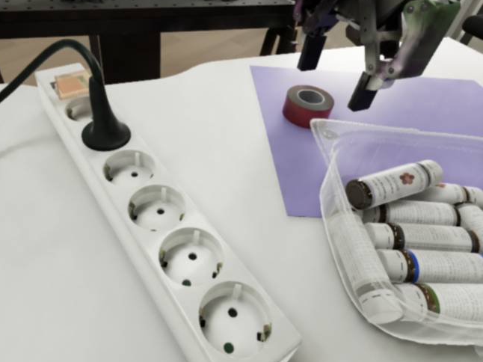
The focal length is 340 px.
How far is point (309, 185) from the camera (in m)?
0.310
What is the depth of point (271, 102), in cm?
40.8
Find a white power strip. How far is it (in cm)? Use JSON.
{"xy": [223, 327], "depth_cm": 19.0}
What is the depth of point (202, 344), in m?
0.167
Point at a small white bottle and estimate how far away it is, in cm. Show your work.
Pixel: (398, 176)
Opposite edges: (389, 169), (399, 198)
Span in the image = sqrt((399 - 389)^2 + (198 - 169)^2) = 31 px
Real span ≈ 2.3 cm
Distance = focal length * real span / span in the image = 340 * 2.3 / 31 = 25.2 cm
